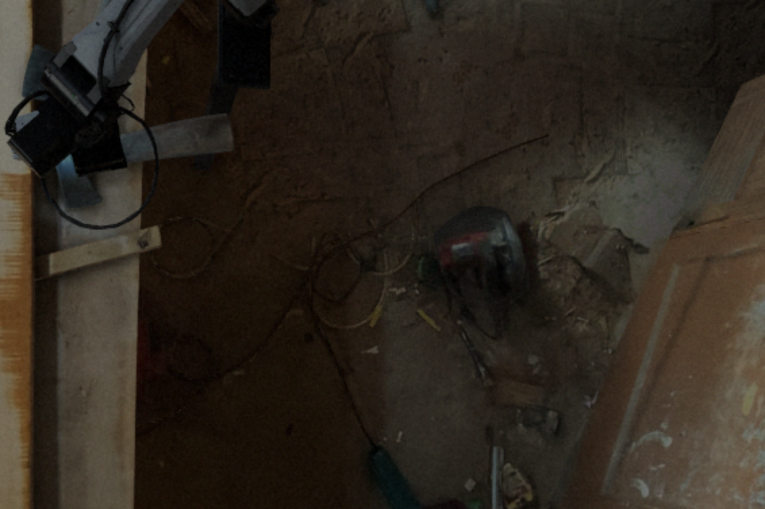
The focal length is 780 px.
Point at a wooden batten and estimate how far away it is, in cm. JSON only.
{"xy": [104, 254], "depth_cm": 116.1}
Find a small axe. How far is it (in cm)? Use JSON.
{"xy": [170, 139], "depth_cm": 118.4}
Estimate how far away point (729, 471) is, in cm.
159.2
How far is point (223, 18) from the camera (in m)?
1.18
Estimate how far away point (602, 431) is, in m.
2.04
